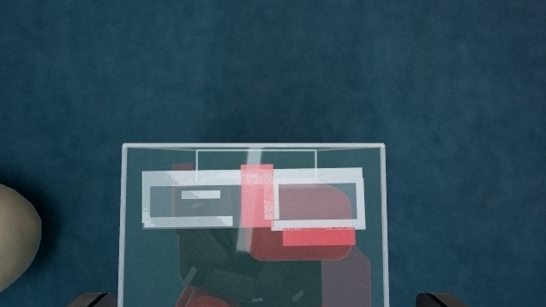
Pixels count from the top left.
Between the point at x=87, y=170 and the point at x=24, y=231, the more distant from the lens is the point at x=87, y=170.
Measured from the camera, the point at x=64, y=165 is 13.4 cm away.
The estimated depth of the point at x=469, y=7 from the camera is 15.5 cm.
